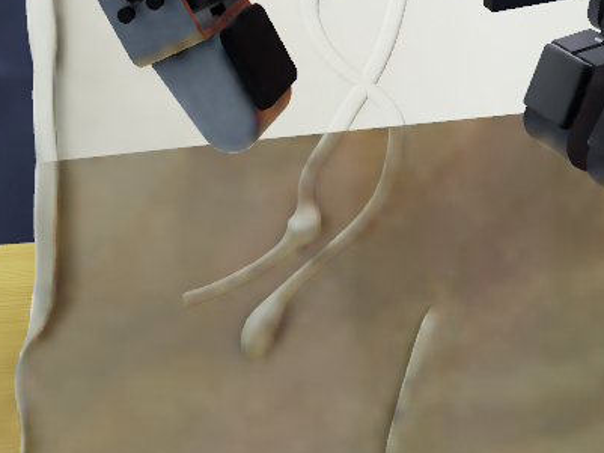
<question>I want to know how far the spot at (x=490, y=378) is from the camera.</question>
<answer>113.2 cm.</answer>
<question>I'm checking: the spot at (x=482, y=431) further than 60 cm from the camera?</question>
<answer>Yes.</answer>
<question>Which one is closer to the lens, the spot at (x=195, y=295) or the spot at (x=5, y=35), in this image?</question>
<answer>The spot at (x=195, y=295).</answer>
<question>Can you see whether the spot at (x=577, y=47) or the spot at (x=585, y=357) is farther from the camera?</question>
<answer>The spot at (x=585, y=357).</answer>
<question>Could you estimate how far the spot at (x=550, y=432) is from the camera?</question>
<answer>116.0 cm.</answer>
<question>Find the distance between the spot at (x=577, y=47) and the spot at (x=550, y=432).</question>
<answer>63.1 cm.</answer>
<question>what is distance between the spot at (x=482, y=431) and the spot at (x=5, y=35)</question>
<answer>89.1 cm.</answer>
